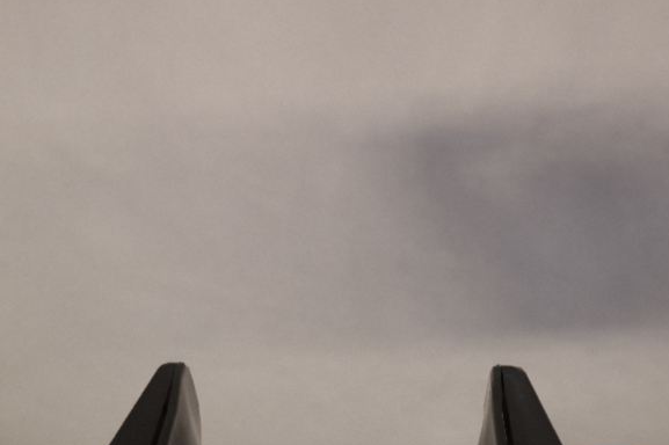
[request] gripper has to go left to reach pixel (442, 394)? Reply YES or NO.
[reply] NO.
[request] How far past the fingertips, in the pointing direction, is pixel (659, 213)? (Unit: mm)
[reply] Around 64 millimetres.
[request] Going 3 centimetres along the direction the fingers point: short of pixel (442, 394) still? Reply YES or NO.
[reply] YES.
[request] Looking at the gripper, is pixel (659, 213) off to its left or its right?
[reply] Right.
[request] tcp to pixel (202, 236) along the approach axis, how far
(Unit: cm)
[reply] Around 6 centimetres.
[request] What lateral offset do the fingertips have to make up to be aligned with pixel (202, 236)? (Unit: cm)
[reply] 3 centimetres left.
